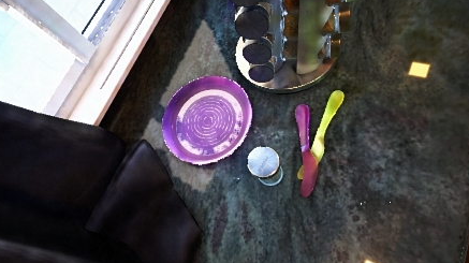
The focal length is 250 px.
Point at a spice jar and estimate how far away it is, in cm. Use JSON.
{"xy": [341, 25], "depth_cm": 34.2}
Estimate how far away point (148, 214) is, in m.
0.458
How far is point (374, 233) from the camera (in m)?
0.350
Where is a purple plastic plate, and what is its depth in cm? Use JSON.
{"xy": [215, 131], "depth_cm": 48.7}
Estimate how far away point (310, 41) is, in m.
0.367
